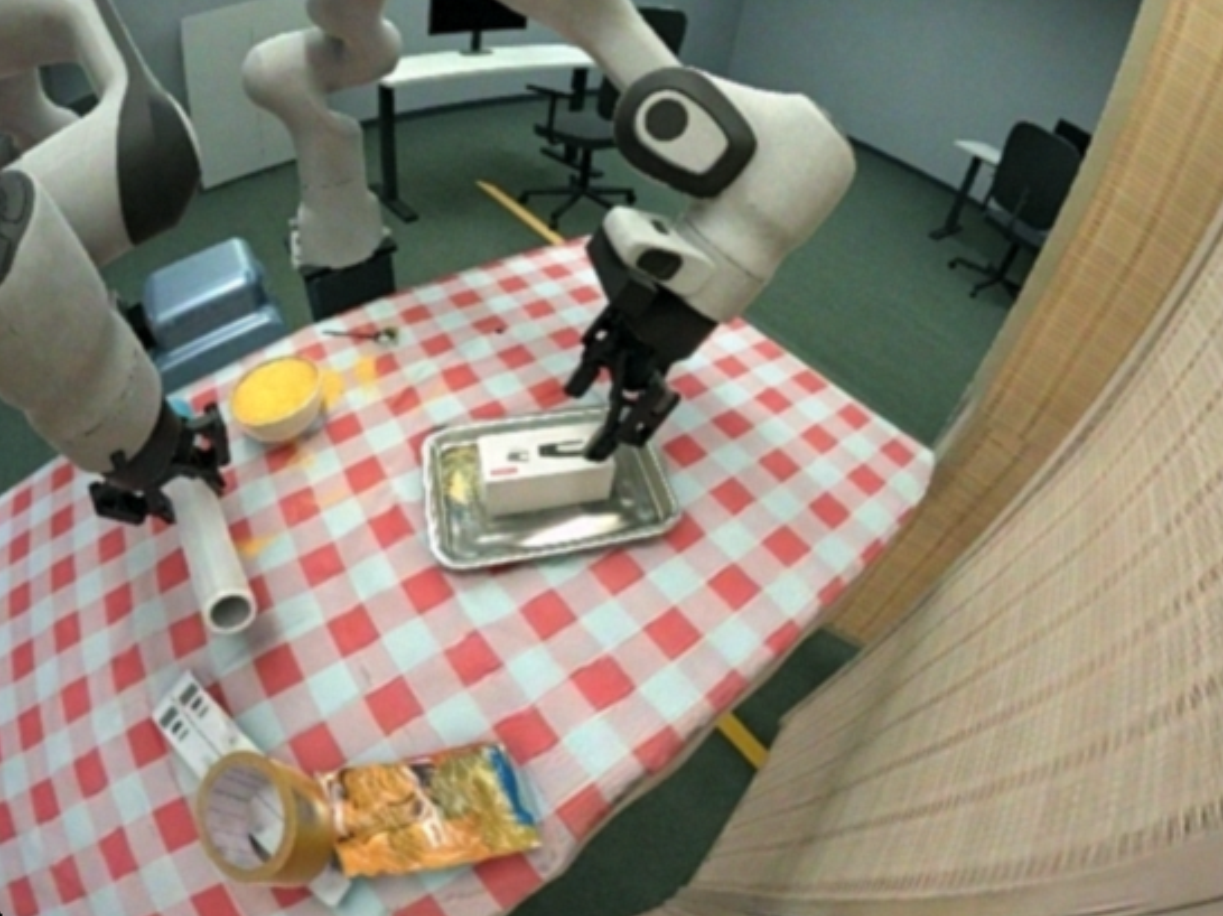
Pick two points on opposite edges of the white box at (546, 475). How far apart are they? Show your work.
Real span ≈ 7.5 cm
Endpoints: (540, 430), (551, 505)
Apparent span = sqrt((551 - 540)^2 + (505 - 430)^2) = 76 px
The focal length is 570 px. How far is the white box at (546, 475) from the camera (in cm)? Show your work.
Distance = focal length * real span / apparent span = 570 * 7.5 / 76 = 56.2 cm
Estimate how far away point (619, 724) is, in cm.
41.3
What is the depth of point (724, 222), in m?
0.38
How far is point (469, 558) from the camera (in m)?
0.48
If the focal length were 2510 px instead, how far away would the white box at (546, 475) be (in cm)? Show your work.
Distance = focal length * real span / apparent span = 2510 * 7.5 / 76 = 247.7 cm
